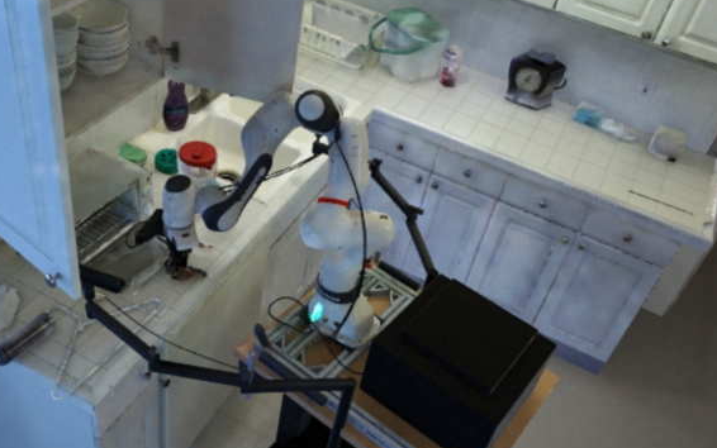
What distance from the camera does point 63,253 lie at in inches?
57.22

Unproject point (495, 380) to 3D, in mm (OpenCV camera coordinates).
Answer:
(348, 397, 1916)

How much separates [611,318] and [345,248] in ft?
5.570

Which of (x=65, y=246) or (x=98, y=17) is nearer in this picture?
(x=65, y=246)

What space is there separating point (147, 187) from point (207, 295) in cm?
38.2

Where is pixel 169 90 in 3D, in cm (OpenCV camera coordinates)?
(-68.1, -48.1, 268.5)

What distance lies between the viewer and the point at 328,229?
1.977 metres

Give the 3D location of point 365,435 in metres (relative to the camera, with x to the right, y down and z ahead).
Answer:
(0.018, 0.567, 2.004)

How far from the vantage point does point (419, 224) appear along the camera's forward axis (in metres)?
3.414

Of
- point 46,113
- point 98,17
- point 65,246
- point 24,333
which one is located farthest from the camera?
point 98,17

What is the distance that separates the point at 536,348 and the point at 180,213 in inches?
40.74

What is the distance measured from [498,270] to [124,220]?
1.701 metres

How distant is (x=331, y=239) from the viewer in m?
1.985

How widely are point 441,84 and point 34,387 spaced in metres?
2.146

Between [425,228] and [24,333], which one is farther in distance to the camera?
[425,228]

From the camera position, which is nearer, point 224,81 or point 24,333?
point 24,333

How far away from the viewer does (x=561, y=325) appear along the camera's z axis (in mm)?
3388

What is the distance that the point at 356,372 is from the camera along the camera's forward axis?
6.882ft

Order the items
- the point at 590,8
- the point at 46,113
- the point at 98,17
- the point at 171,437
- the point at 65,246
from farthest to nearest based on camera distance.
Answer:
1. the point at 590,8
2. the point at 171,437
3. the point at 98,17
4. the point at 65,246
5. the point at 46,113

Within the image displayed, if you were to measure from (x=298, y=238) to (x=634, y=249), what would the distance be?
1.327 metres

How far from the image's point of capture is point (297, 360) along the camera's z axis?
211.1cm

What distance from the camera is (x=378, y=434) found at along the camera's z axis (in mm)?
1970

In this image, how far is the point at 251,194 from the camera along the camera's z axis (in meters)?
2.057
